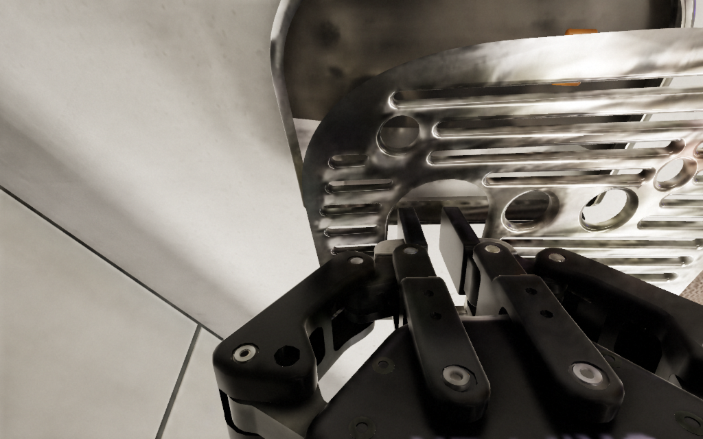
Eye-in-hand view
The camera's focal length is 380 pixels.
<question>From the camera's viewpoint, is the drip tray grid near (609, 56) closer in than the surface at (652, 191)? Yes or no?</question>
<answer>Yes.</answer>
<question>Where along the depth axis is the surface at (458, 434), counting from the camera? A rough figure will do.</question>
<answer>3 inches.</answer>
<question>Please give distance of the surface at (618, 64) from the surface at (76, 125). A rough figure will do.</question>
<answer>11 inches.</answer>
<question>Which is farther away in this picture, the surface at (618, 64) or the surface at (409, 136)?</question>
<answer>The surface at (409, 136).</answer>
